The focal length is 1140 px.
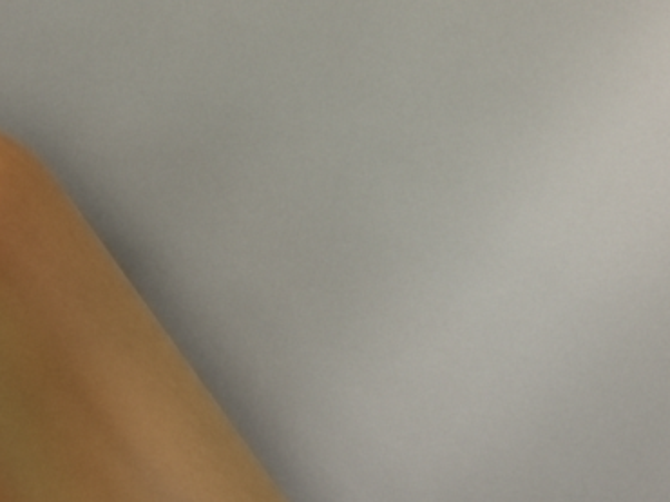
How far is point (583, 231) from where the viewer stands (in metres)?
0.225

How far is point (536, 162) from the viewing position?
0.225 metres

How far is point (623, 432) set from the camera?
0.226 metres

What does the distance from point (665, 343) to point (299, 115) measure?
8.5 cm

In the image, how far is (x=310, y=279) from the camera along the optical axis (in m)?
0.224

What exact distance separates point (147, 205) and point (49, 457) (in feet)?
0.219

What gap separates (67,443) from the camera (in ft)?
0.560

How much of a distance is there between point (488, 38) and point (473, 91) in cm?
1.0

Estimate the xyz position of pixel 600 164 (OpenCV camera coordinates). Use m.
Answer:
(0.052, -0.017, 0.225)

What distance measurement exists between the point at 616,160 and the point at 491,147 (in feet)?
0.080

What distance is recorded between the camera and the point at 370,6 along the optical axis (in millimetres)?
223

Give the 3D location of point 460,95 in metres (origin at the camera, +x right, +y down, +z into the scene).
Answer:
(0.024, -0.030, 0.224)

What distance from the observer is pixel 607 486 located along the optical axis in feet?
0.743

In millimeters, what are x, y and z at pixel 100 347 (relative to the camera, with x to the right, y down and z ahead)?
(-37, 15, 177)

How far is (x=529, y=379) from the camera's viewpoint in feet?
0.740

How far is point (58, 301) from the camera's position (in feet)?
0.577

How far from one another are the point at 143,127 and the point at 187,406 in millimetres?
64
